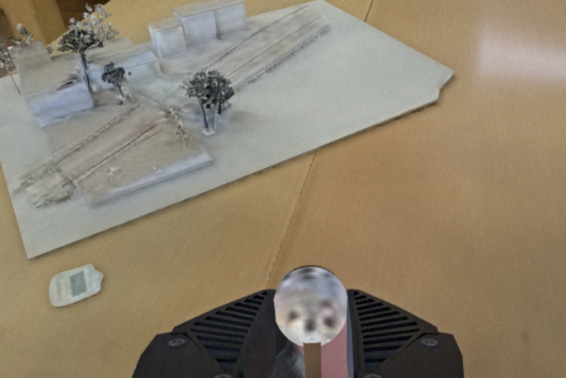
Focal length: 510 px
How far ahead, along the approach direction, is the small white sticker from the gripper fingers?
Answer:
211 millimeters.
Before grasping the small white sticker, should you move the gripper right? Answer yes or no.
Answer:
No.
